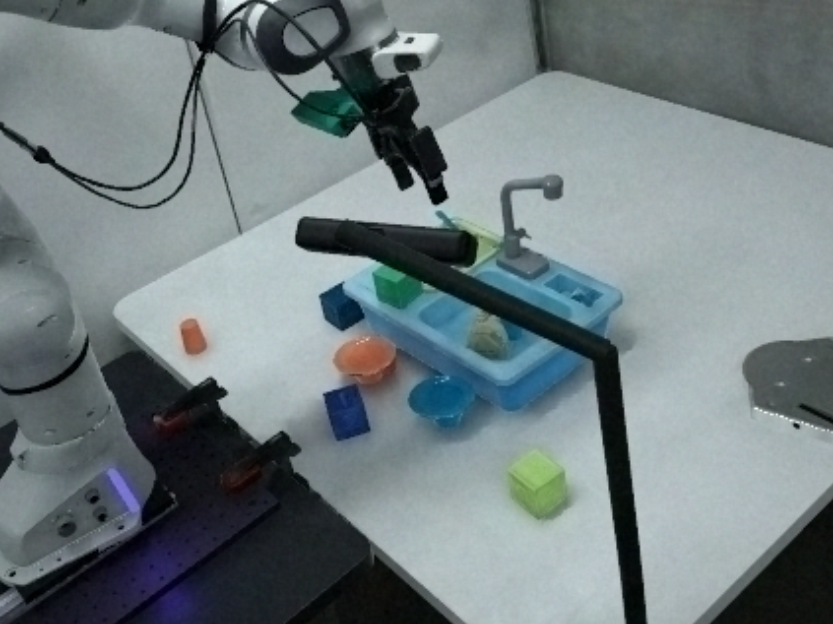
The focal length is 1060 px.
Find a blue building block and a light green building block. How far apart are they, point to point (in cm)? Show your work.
Blue building block: at (347, 404), depth ≈ 157.2 cm
Light green building block: at (544, 477), depth ≈ 137.6 cm
Offset across the image ≈ 26.6 cm
Depth offset = 157.2 − 137.6 = 19.6 cm
Distance = √(offset across the image² + depth offset²) = √(26.6² + 19.6²) = 33.0 cm
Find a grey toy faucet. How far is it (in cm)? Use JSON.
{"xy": [552, 186], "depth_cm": 155.5}
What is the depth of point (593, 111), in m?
2.366
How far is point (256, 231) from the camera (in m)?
2.170
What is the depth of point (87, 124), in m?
1.893
